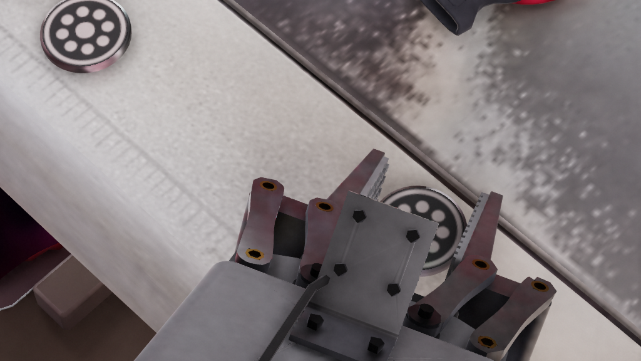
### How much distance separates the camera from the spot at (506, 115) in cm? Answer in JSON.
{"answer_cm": 57.4}

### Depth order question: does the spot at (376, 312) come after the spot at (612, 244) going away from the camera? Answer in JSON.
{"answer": false}

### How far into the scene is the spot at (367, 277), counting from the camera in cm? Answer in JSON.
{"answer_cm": 39.6}

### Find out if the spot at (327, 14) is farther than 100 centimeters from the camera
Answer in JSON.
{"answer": false}

